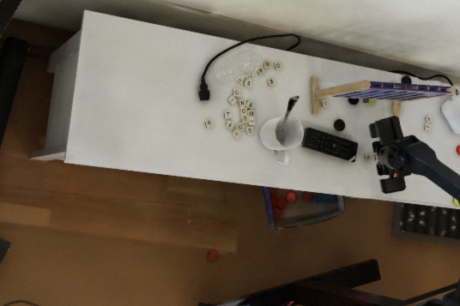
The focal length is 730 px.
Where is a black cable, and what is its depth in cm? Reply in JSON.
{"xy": [204, 94], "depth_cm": 181.8}
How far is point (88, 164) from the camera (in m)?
1.712
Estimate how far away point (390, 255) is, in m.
2.747
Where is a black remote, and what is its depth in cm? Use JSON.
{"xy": [332, 147], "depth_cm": 194.3}
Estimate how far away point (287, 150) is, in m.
1.917
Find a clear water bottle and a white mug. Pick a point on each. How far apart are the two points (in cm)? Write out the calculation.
Clear water bottle: pixel (240, 59), depth ≈ 171.8 cm
White mug: pixel (269, 138), depth ≈ 182.6 cm
Offset across the image ≈ 20.5 cm
Depth offset = 182.6 - 171.8 = 10.8 cm
Straight-line distance = √(offset across the image² + depth offset²) = √(20.5² + 10.8²) = 23.2 cm
